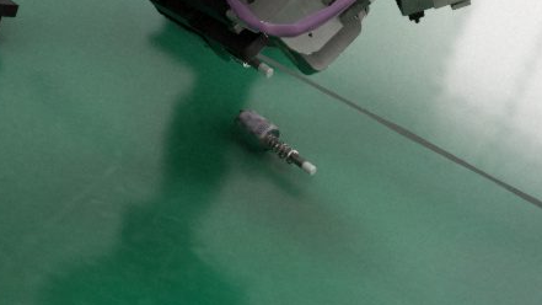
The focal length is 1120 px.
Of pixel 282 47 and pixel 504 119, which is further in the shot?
pixel 504 119

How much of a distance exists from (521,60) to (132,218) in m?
1.134

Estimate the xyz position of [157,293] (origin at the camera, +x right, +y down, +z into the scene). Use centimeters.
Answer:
(-6.3, 7.8, 62.3)

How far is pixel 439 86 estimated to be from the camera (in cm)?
134.3

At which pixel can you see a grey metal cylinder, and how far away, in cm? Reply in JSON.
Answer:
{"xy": [250, 123], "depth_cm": 89.1}

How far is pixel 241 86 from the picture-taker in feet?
3.403

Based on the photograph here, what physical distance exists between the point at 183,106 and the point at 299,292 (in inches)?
11.03

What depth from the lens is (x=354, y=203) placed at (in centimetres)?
87.0

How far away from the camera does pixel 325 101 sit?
43.23 inches

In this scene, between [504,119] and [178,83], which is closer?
[178,83]

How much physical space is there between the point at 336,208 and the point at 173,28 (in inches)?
14.23

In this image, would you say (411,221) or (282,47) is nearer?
(282,47)

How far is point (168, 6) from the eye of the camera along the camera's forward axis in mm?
730

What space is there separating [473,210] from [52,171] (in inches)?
15.91

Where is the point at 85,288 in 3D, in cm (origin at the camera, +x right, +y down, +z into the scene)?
(-9.9, 7.3, 59.8)

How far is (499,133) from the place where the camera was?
124.7cm

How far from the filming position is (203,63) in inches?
41.69

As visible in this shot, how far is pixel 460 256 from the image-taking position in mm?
852
